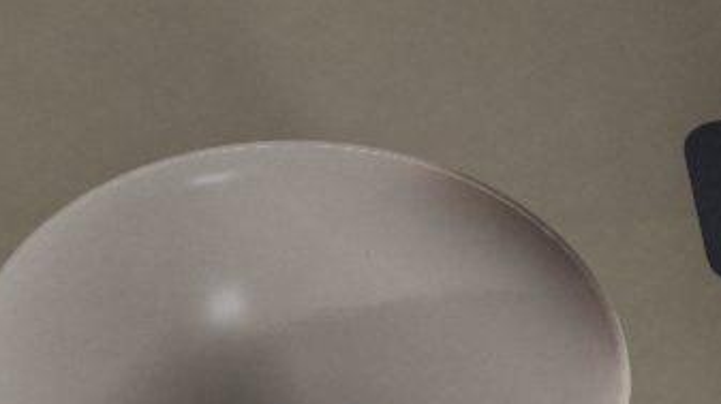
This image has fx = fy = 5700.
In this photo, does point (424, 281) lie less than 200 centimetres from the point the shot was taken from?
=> yes
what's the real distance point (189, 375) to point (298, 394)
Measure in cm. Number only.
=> 2
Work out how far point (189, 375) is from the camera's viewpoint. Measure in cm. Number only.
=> 104
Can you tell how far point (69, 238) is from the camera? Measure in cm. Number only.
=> 102
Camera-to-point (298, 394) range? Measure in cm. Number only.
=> 104
